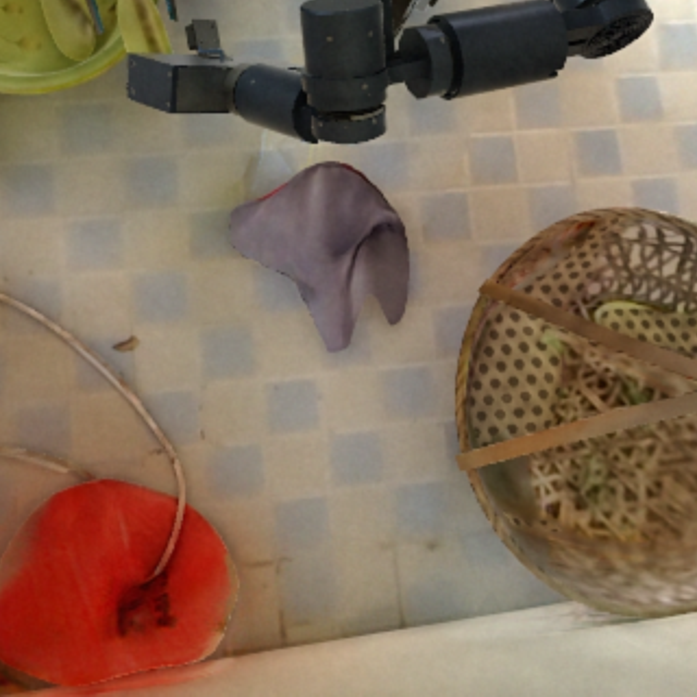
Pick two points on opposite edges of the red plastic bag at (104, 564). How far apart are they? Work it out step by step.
Actual size ≈ 22.2 cm
Opposite edges: (87, 481), (128, 675)
Size in the image = √((128 − 87)² + (675 − 481)²) = 198 px
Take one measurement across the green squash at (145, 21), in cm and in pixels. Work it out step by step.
Actual size ≈ 4.4 cm
Opposite edges: (119, 30), (160, 17)
Size in the image = √((160 − 119)² + (30 − 17)²) = 43 px
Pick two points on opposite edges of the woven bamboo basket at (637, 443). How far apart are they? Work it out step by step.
Actual size ≈ 48.4 cm
Opposite edges: (642, 209), (642, 618)
Size in the image = 618 − 209 = 409 px
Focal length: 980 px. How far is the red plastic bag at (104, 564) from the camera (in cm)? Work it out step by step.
Distance = focal length × actual size ÷ size in the image = 980 × 22.2 ÷ 198 = 109.9 cm
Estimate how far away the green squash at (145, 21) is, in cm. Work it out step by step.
Distance = focal length × actual size ÷ size in the image = 980 × 4.4 ÷ 43 = 100.3 cm
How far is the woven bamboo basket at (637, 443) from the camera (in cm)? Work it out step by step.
Distance = focal length × actual size ÷ size in the image = 980 × 48.4 ÷ 409 = 116.0 cm
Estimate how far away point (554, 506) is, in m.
1.25
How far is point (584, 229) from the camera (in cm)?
121.2
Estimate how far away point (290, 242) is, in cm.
120.9
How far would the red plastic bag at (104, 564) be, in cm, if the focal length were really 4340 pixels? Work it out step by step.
Distance = focal length × actual size ÷ size in the image = 4340 × 22.2 ÷ 198 = 486.6 cm
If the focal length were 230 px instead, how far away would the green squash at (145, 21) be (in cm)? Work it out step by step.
Distance = focal length × actual size ÷ size in the image = 230 × 4.4 ÷ 43 = 23.5 cm
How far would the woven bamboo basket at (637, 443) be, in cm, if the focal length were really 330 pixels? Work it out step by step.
Distance = focal length × actual size ÷ size in the image = 330 × 48.4 ÷ 409 = 39.1 cm
